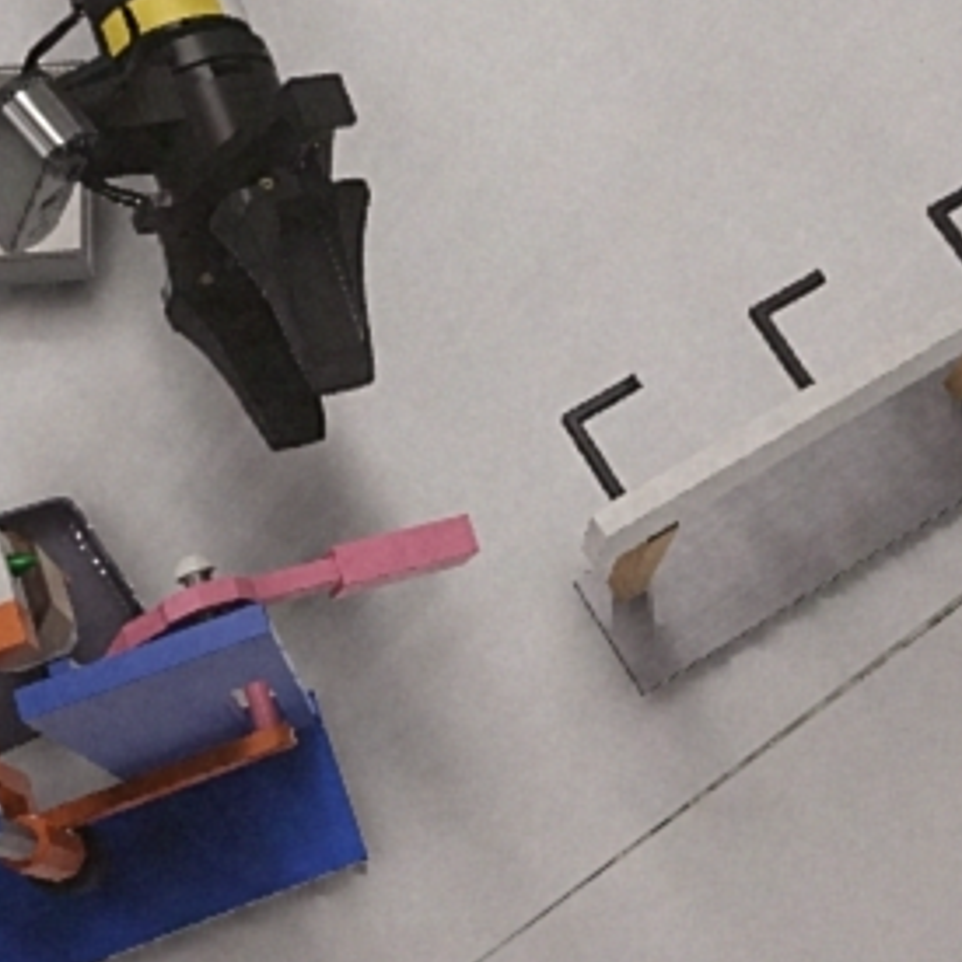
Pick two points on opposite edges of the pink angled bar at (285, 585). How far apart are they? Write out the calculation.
True size ≈ 12.3 cm
Edge pixels: (123, 628), (475, 535)
Size in pixels = √((475 - 123)² + (628 - 535)²) = 364 px
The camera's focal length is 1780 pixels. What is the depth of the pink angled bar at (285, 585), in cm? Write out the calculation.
Distance = focal length · true size / size in pixels = 1780 · 12.3 / 364 = 60.1 cm
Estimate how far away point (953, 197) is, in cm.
70.9
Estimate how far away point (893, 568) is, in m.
0.802
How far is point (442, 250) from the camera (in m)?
0.854
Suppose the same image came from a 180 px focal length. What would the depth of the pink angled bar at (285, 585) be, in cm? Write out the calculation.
Distance = focal length · true size / size in pixels = 180 · 12.3 / 364 = 6.1 cm
